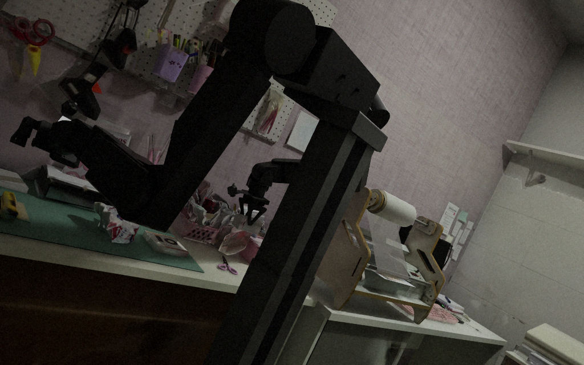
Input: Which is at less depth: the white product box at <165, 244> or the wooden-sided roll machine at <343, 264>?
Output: Closer: the white product box
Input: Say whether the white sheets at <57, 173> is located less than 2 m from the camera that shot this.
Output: Yes.
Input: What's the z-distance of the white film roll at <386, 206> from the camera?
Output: Looks like 1.54 m.
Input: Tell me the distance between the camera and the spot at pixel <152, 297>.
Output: I'd estimate 1.09 m.
